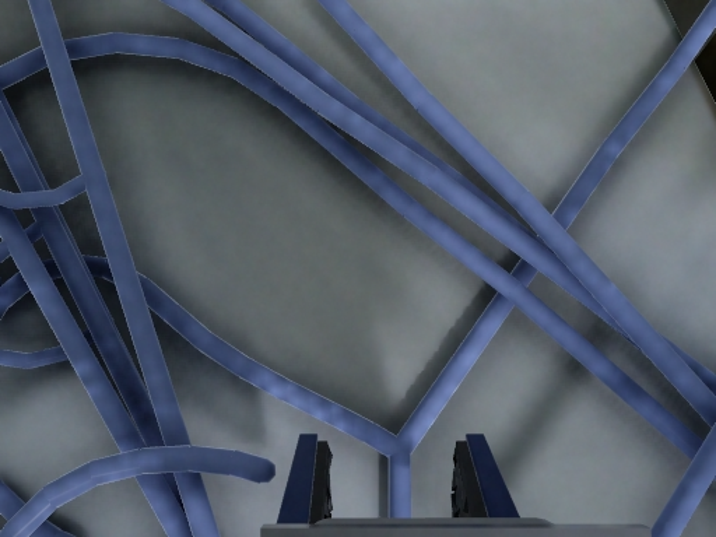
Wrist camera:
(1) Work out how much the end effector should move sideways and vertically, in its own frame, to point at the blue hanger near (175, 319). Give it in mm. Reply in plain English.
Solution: Move the gripper 52 mm left and 24 mm up.
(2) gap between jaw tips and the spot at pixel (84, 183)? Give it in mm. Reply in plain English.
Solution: About 100 mm straight-line.
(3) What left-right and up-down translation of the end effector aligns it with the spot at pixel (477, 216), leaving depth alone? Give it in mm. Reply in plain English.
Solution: You'd go 22 mm right and 50 mm up.
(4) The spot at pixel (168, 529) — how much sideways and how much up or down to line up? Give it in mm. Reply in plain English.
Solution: Correction is 47 mm left and 11 mm down.
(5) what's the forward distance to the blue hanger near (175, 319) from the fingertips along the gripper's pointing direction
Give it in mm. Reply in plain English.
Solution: Estimated 43 mm.
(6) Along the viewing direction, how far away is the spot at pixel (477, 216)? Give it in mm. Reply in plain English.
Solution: Approximately 196 mm.
